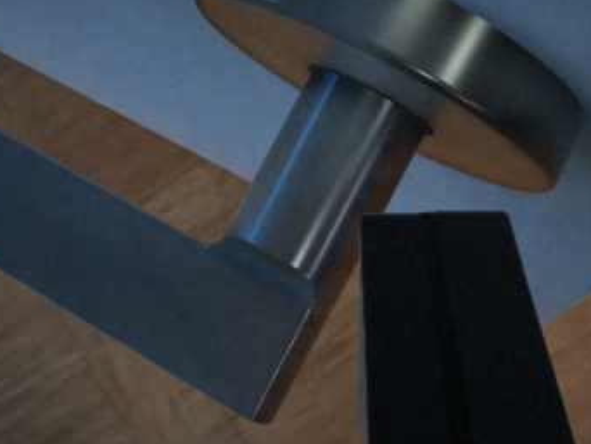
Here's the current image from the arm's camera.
Find the depth of the spot at pixel (431,0). Report lengths in millimeters. -> About 124 millimeters.
In this photo, does the spot at pixel (54,7) lie less than 600 millimeters from the point the shot was taken from? (Y/N) -> Y.
How far does the spot at pixel (498,273) lie from the point of view of this shot, in millimeters? -> About 64 millimeters.
What's the depth to the spot at pixel (560,218), in millimeters? -> About 247 millimeters.
is the camera less than 60 millimeters away from the spot at pixel (505,151)
(Y/N) -> N.
Estimate the camera's range to the spot at pixel (50,401). Report lengths in millimeters. -> About 1158 millimeters.
How far back from the lens is the spot at pixel (201,173), in millimeters? -> About 1156 millimeters.
